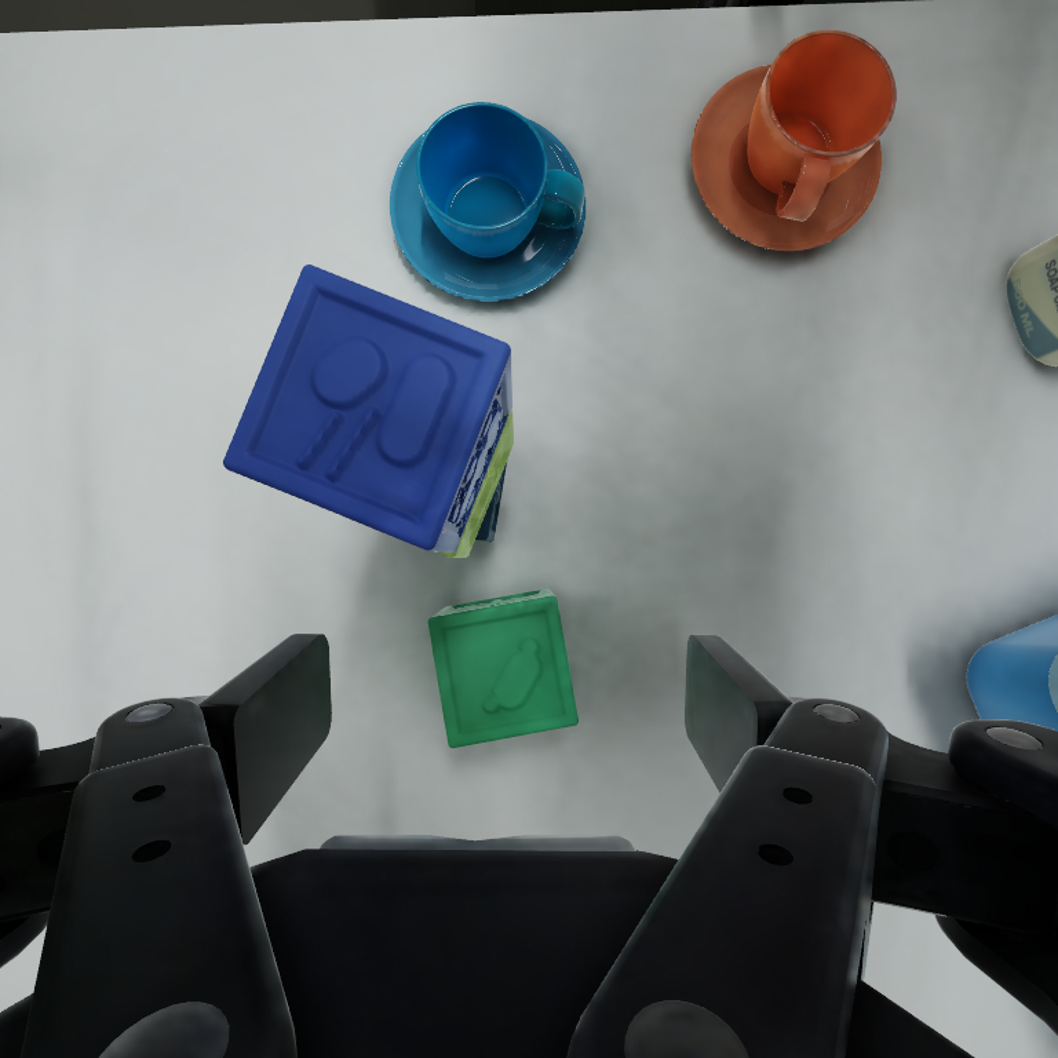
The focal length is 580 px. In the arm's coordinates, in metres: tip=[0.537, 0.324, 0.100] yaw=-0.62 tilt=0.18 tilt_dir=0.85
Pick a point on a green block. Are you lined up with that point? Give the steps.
Green block: at (491, 659)
Going straight down, the gripper lands at: (512, 614)
Offset right in the image ~ -0.009 m
Offset up in the image ~ -0.019 m
Image right, in the arm's axes = (cos(yaw), sin(yaw)) = (cos(-0.62), sin(-0.62)) = (0.814, -0.581)
Image up, in the arm's axes = (-sin(yaw), cos(yaw)) = (0.581, 0.814)
Move = offset right * image right + offset up * image up = -0.009 * (0.814, -0.581) + (-0.019) * (0.581, 0.814) = (-0.018, -0.010) m
New position = tip + move = (0.537, 0.324) + (-0.018, -0.010) = (0.519, 0.314) m
Length of the move = sqrt((-0.018)**2 + (-0.010)**2) = 0.021 m
Lined up (within 0.02 m)? 0.021 >= 0.02, so no
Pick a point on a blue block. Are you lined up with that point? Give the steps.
Blue block: at (371, 385)
Going straight down, the gripper lands at: (512, 614)
Offset right in the image ~ -0.032 m
Offset up in the image ~ 0.064 m
Image right, in the arm's axes = (cos(yaw), sin(yaw)) = (cos(-0.62), sin(-0.62)) = (0.814, -0.581)
Image up, in the arm's axes = (-sin(yaw), cos(yaw)) = (0.581, 0.814)
Move = offset right * image right + offset up * image up = -0.032 * (0.814, -0.581) + 0.064 * (0.581, 0.814) = (0.011, 0.071) m
New position = tip + move = (0.537, 0.324) + (0.011, 0.071) = (0.548, 0.395) m
Length of the move = sqrt(0.011**2 + 0.071**2) = 0.072 m
Lined up (within 0.02 m)? 0.072 >= 0.02, so no
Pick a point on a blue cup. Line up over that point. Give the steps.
Blue cup: at (484, 168)
Going straight down, the gripper lands at: (512, 614)
Offset right in the image ~ -0.014 m
Offset up in the image ~ 0.218 m
Image right, in the arm's axes = (cos(yaw), sin(yaw)) = (cos(-0.62), sin(-0.62)) = (0.814, -0.581)
Image up, in the arm's axes = (-sin(yaw), cos(yaw)) = (0.581, 0.814)
Move = offset right * image right + offset up * image up = -0.014 * (0.814, -0.581) + 0.218 * (0.581, 0.814) = (0.115, 0.186) m
New position = tip + move = (0.537, 0.324) + (0.115, 0.186) = (0.652, 0.510) m
Length of the move = sqrt(0.115**2 + 0.186**2) = 0.219 m
Lined up before moving (within 0.02 m)? 0.219 >= 0.02, so no
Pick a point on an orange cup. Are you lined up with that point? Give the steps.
Orange cup: at (817, 141)
Going straight down, the gripper lands at: (512, 614)
Offset right in the image ~ 0.156 m
Offset up in the image ~ 0.237 m
Image right, in the arm's axes = (cos(yaw), sin(yaw)) = (cos(-0.62), sin(-0.62)) = (0.814, -0.581)
Image up, in the arm's axes = (-sin(yaw), cos(yaw)) = (0.581, 0.814)
Move = offset right * image right + offset up * image up = 0.156 * (0.814, -0.581) + 0.237 * (0.581, 0.814) = (0.265, 0.102) m
New position = tip + move = (0.537, 0.324) + (0.265, 0.102) = (0.802, 0.426) m
Length of the move = sqrt(0.265**2 + 0.102**2) = 0.284 m
Lined up (within 0.02 m)? 0.284 >= 0.02, so no
